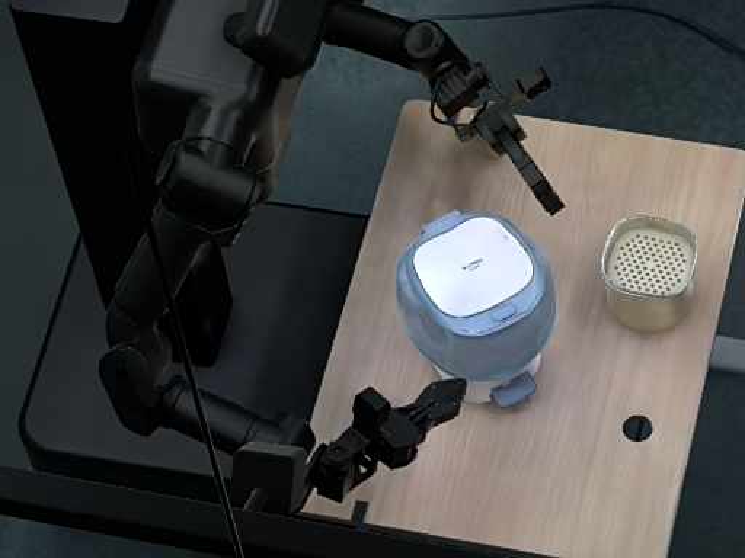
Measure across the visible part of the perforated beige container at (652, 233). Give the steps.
True size: about 14.3 cm
Opposite edges: (605, 245), (693, 267)
Size in the image = sqrt((693 - 605)^2 + (267 - 245)^2) = 91 px
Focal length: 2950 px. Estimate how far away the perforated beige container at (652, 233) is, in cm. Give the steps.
Distance from the camera = focal length * true size / size in the image = 2950 * 14.3 / 91 = 463.6 cm
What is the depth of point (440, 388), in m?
4.48
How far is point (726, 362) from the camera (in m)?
5.41
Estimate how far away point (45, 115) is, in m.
4.57
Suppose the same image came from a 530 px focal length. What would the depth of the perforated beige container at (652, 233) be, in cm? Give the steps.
Distance from the camera = focal length * true size / size in the image = 530 * 14.3 / 91 = 83.3 cm
